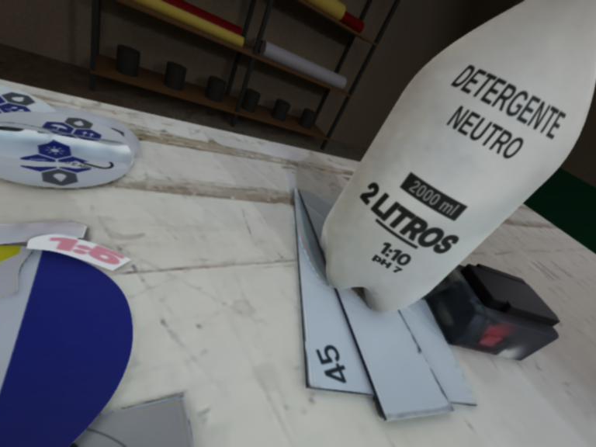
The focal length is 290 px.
Operator: Tell me the distance from the camera to the narrow light grey plate at [393, 348]. Measure in inches.
Robot: 9.6 inches.
Operator: what depth is the white plastic bottle at [516, 83] at
Measure in inches.
Robot: 6.1 inches.
Operator: More than 14 inches between the camera and pixel [512, 188]? Write 1 for yes and 0 for no.
Robot: 0
